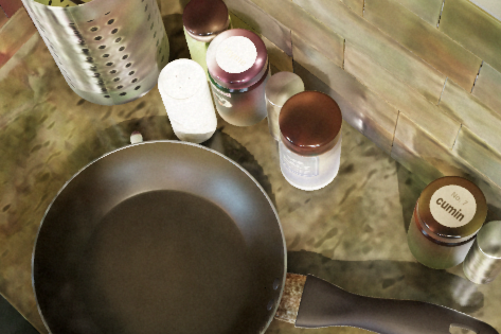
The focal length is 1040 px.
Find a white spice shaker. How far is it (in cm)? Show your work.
Position in the image: (185, 92)
Edges: (165, 107), (210, 95)
Span in pixels = √((210 - 165)² + (107 - 95)²) = 47 px
Physical span ≈ 3.7 cm
Depth = focal length × physical span / span in pixels = 1040 × 3.7 / 47 = 81.9 cm
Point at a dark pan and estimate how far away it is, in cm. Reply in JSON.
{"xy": [122, 270], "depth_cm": 85.0}
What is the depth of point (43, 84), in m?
0.92
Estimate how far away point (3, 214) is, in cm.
89.1
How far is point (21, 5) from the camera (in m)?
0.89
